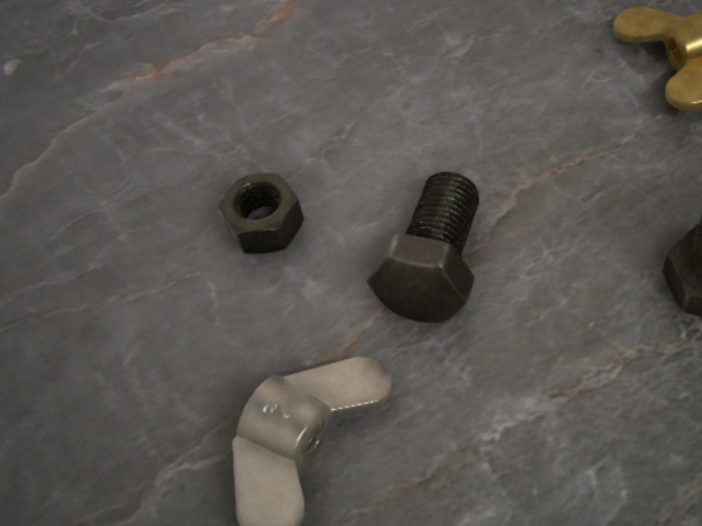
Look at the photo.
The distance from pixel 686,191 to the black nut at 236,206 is 12.8 cm.
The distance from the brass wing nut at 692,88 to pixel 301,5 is 13.7 cm.
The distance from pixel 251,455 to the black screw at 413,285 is 5.9 cm.
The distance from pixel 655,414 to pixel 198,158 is 15.7 cm.
